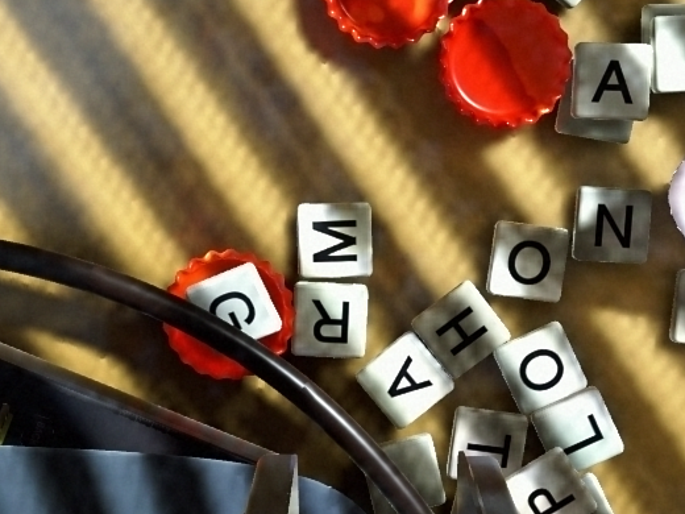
wrist cam up-down from the gripper's centerline to the small red crown cap near (x=394, y=7) - 0.092m up
sideways alignment to the black cable - 0.006m to the right
gap fingertips the spot at (x=103, y=158) - 0.127m
the letter tile near (x=398, y=385) separation from fingertips - 0.089m
the black cable depth along approach from the fingertips - 0.078m
left/right shift for the small red crown cap near (x=394, y=7) - 0.006m to the right
